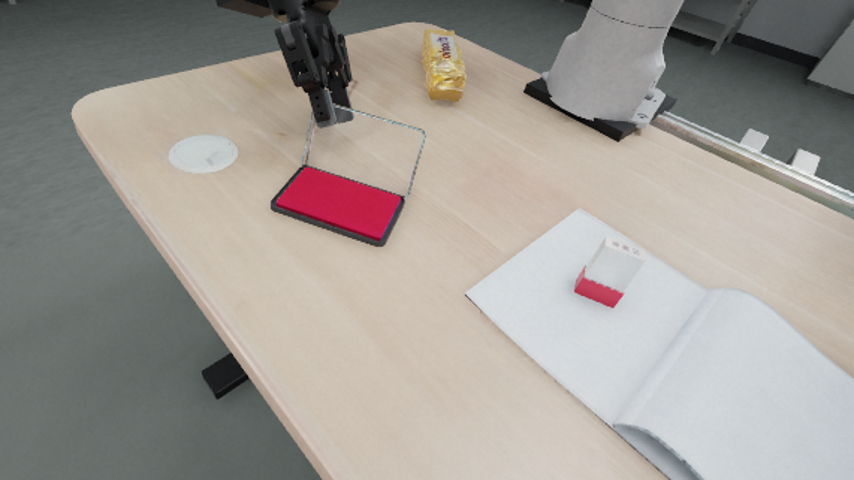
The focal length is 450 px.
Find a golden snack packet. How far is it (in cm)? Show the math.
Pixel: (444, 66)
Endpoints: (423, 65), (464, 65)
Apparent span = 464 - 423 = 41 px
Actual span ~ 6.6 cm
Depth = focal length * actual span / apparent span = 450 * 6.6 / 41 = 72.4 cm
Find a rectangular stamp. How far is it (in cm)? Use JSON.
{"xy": [604, 277], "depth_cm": 41.1}
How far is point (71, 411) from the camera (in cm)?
95.2
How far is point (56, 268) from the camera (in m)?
1.219
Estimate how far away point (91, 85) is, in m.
1.942
